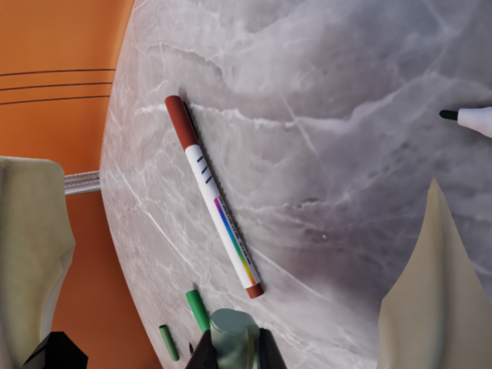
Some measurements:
What is the forward (approach-axis) distance from the jaw tips to the reddish-brown cylinder at (179, 113)?
Answer: 115 millimetres
Relative to the TCP, is the green pen cap at (173, 354) off to the right? Reply YES or NO.
Answer: NO
Q: in the gripper's own frame, how should the end effector translate to align with the reddish-brown cylinder at (179, 113)?
Answer: Left by 40 millimetres; up by 68 millimetres
In the wrist camera's image, what's the vertical gap between the green pen cap at (173, 354) and the gripper's pointing direction?
Answer: Down by 277 millimetres
side-to-side offset of the white pen at (243, 270) from fingertips
Answer: Right by 2 millimetres
